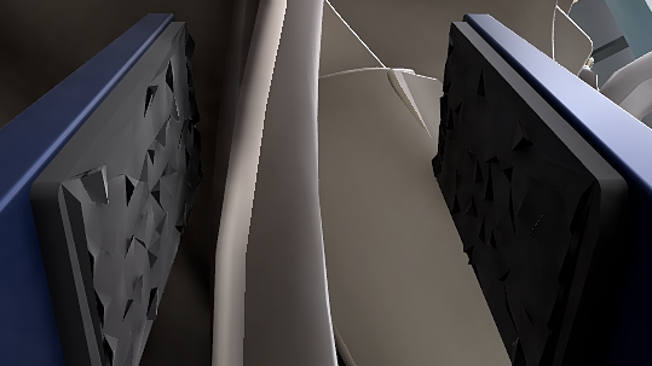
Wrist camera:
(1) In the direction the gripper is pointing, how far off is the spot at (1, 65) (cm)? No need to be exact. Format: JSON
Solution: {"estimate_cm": 8}
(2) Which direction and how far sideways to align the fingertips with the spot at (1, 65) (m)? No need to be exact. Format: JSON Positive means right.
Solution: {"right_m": -0.09}
